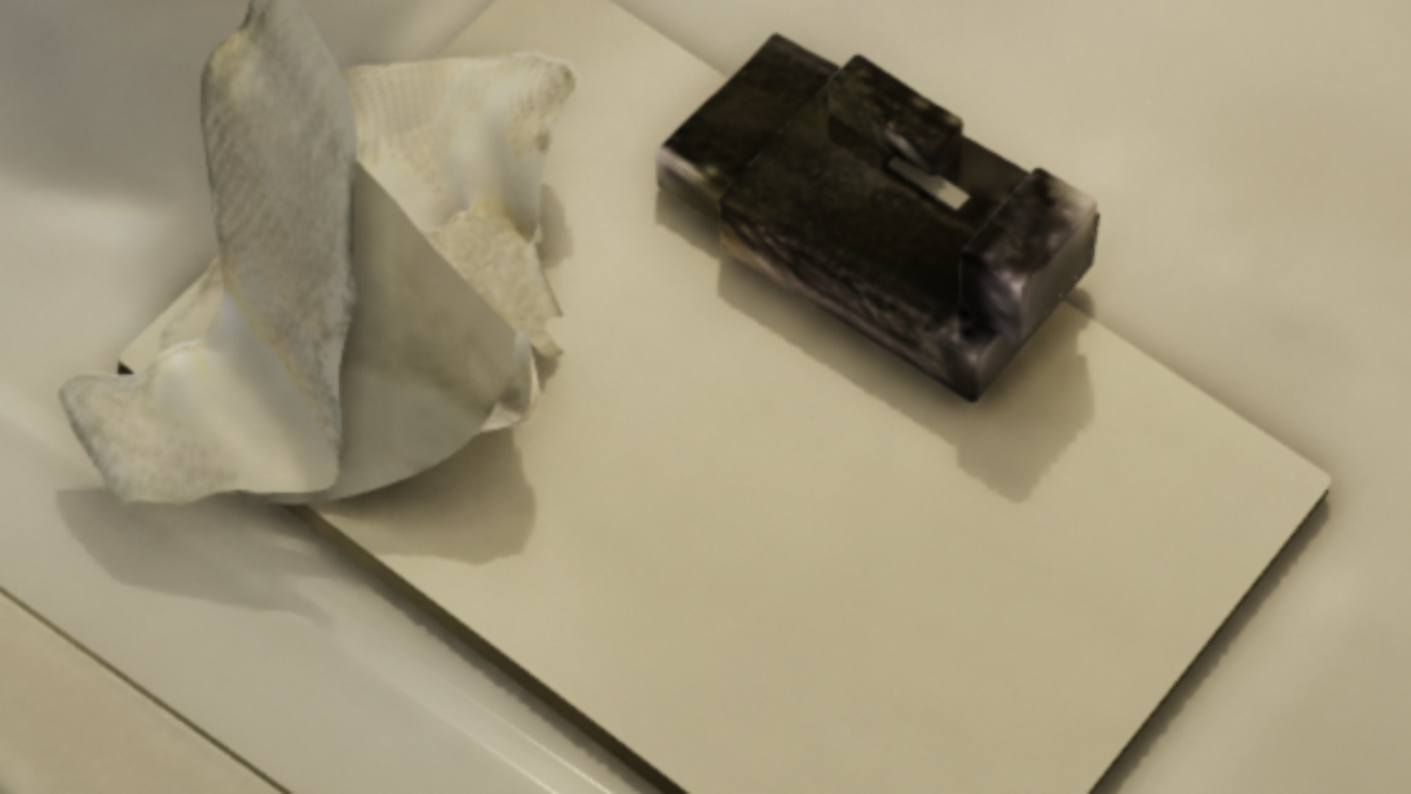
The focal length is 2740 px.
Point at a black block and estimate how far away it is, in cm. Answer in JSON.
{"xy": [967, 290], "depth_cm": 73.7}
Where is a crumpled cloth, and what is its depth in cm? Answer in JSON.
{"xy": [332, 285], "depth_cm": 69.8}
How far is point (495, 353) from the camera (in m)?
0.72
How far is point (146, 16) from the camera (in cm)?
84.3
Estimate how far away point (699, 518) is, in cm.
74.8
